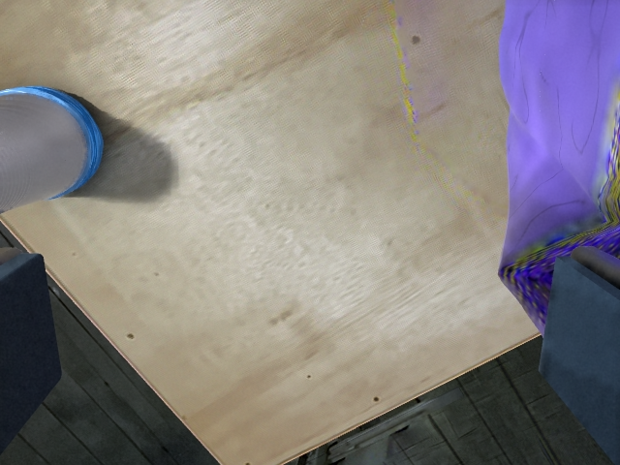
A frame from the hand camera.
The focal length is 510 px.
<question>How far is the spot at (589,146) displaced sideways from the gripper fingers in centimeters?</question>
<answer>Right by 7.0 cm</answer>
<question>How far is the spot at (511,206) displaced sideways from the gripper fingers in centimeters?</question>
<answer>Right by 7.8 cm</answer>
<question>How far is the spot at (528,77) displaced sideways from the gripper fingers in centimeters?</question>
<answer>Right by 8.2 cm</answer>
<question>Tell me the distance from the viewpoint to the spot at (511,206). [centimeters]</question>
<answer>Roughly 18.6 cm</answer>
<question>Is the spot at (589,146) still farther away than 10 cm along the line the tool tip is pointing?</question>
<answer>Nope</answer>
